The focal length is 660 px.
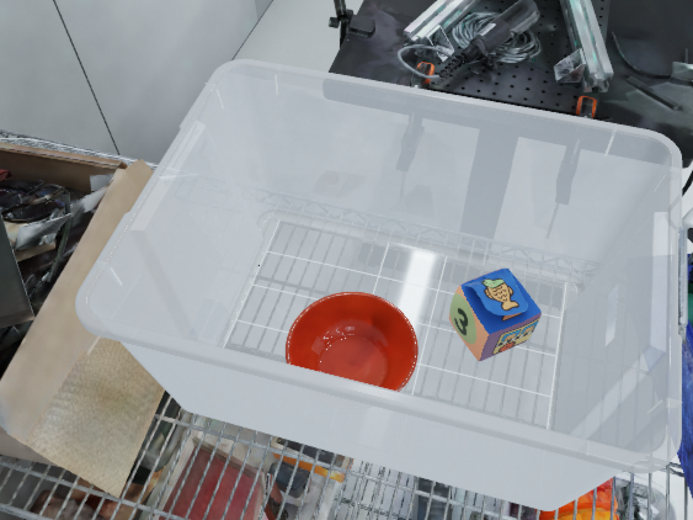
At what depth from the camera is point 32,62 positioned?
4.676 ft

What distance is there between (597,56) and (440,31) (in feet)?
0.857

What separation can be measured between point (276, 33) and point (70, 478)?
168.1 centimetres

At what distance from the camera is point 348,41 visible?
1176mm

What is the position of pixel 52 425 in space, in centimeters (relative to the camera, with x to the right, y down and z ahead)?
(-29.0, 16.3, 65.4)

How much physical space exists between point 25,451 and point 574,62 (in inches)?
38.48

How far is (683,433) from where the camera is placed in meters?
0.743

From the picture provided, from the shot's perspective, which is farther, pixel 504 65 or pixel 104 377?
pixel 504 65

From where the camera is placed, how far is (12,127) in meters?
1.417

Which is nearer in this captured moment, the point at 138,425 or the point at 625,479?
the point at 138,425

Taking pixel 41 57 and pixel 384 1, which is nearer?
pixel 384 1

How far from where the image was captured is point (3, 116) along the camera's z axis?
138.4cm

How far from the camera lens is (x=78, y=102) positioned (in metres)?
1.599

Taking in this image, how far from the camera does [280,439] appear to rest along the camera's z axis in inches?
46.49

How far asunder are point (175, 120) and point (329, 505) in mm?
1348

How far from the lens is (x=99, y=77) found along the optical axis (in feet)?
5.415

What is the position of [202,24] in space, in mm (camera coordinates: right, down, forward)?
(-446, -731, 2070)
